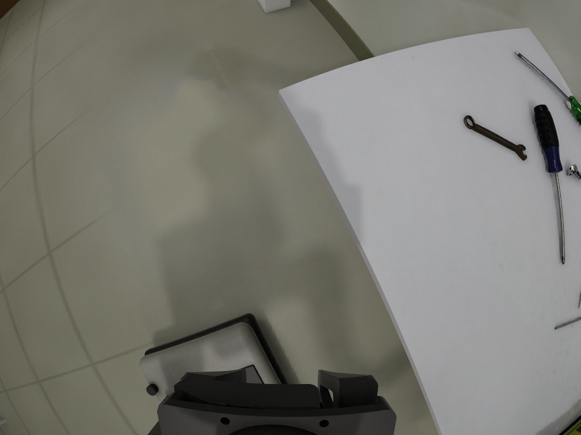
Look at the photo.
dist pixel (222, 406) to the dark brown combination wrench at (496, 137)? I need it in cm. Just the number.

42.7

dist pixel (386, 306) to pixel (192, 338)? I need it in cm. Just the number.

82.7

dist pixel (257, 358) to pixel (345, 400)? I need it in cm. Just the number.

78.9

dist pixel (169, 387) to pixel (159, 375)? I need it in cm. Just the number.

5.7

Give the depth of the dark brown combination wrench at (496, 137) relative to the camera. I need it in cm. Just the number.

30.3

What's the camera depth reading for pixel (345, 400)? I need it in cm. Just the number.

11.7

